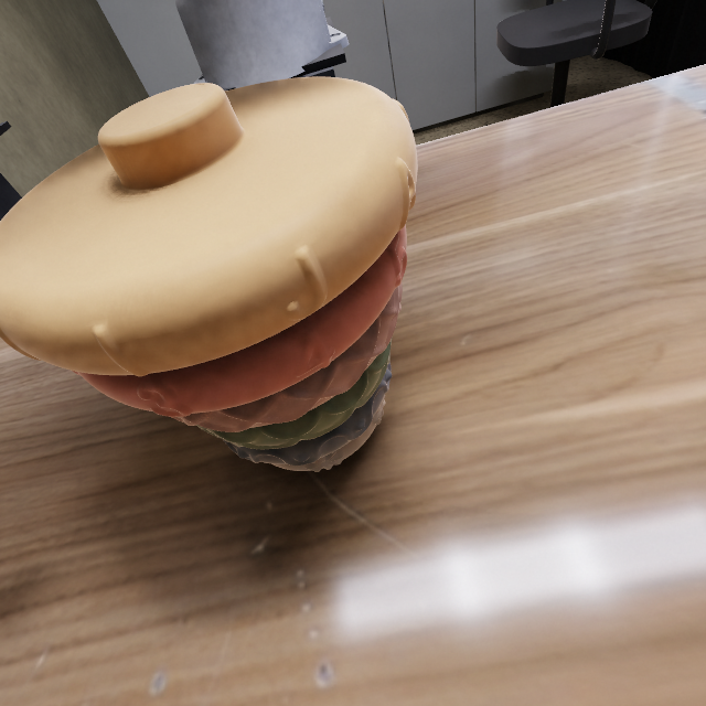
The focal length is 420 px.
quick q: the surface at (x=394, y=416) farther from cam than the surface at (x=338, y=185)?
Yes
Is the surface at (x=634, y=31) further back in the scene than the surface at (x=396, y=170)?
Yes
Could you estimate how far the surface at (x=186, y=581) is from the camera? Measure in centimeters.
Approx. 12.6 centimetres
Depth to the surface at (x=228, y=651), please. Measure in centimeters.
Approx. 11.1 centimetres
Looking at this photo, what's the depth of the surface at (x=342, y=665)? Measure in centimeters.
Approx. 10.3 centimetres
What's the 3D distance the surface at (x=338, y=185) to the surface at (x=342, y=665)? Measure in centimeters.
Approx. 11.0 centimetres
